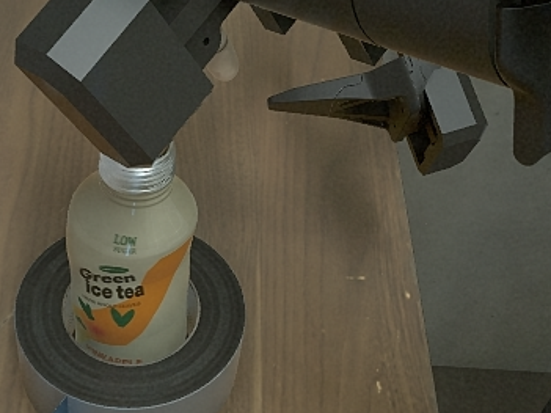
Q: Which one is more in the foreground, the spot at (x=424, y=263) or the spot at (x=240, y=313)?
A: When the spot at (x=424, y=263) and the spot at (x=240, y=313) are compared by distance to the camera, the closer is the spot at (x=240, y=313).
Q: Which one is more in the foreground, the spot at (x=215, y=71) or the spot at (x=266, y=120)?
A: When the spot at (x=215, y=71) and the spot at (x=266, y=120) are compared by distance to the camera, the closer is the spot at (x=215, y=71).
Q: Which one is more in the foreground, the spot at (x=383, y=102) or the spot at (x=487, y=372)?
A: When the spot at (x=383, y=102) and the spot at (x=487, y=372) are compared by distance to the camera, the closer is the spot at (x=383, y=102).
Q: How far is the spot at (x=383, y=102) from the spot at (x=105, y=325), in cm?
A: The spot at (x=105, y=325) lies at a distance from the spot at (x=383, y=102) of about 19.4 centimetres.
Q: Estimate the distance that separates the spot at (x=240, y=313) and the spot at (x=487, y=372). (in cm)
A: Straight-line distance, the spot at (x=240, y=313) to the spot at (x=487, y=372): 121.1 centimetres.
